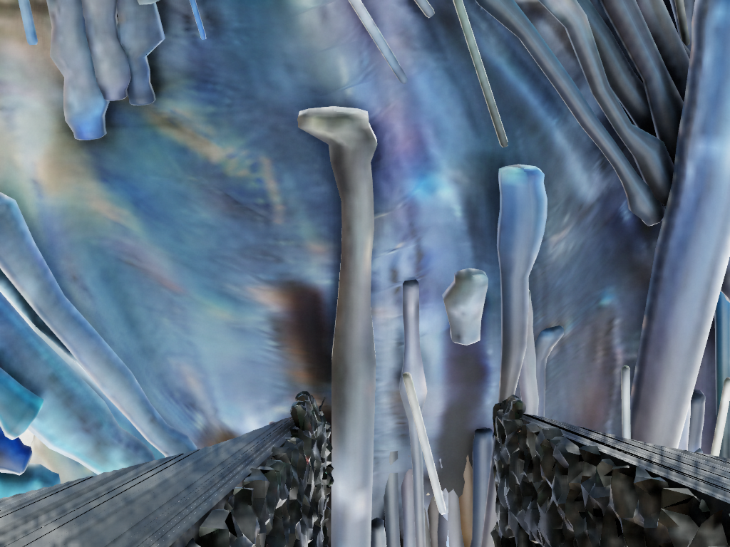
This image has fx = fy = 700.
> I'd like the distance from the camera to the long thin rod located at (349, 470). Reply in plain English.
Estimated at 4.5in.
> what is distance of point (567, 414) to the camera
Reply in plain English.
Its depth is about 5.2in.
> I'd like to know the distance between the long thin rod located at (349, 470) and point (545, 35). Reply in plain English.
Around 2.9in.
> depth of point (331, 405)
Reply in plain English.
It's 4.5in away.
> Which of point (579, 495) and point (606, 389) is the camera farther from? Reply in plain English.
It's point (606, 389).
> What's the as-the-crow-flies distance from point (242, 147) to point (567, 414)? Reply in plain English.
My estimate is 3.0in.
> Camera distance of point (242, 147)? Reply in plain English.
4.1in.
